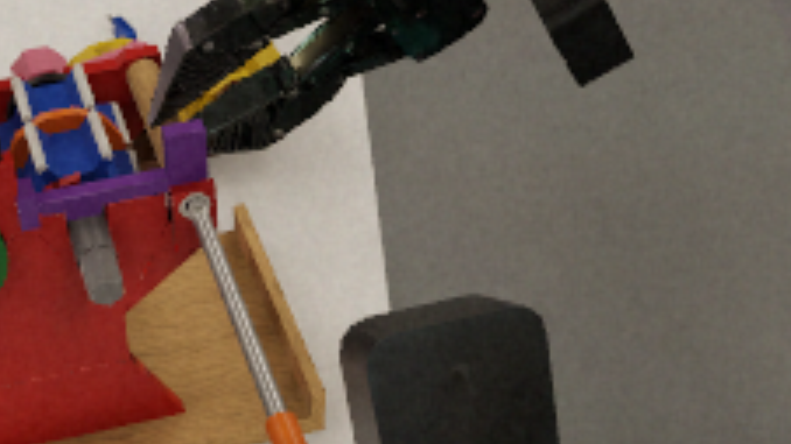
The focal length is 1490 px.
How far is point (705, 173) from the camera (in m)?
2.18
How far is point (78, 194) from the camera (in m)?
0.72
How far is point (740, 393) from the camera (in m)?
1.88
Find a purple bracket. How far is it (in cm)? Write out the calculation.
Position in the image: (194, 141)
Opposite edges: (67, 219), (206, 146)
Size in the image = √((206 - 67)² + (219 - 146)²) = 157 px
Actual size ≈ 7.7 cm
Distance from the camera = focal length · actual size / size in the image = 1490 · 7.7 / 157 = 73.1 cm
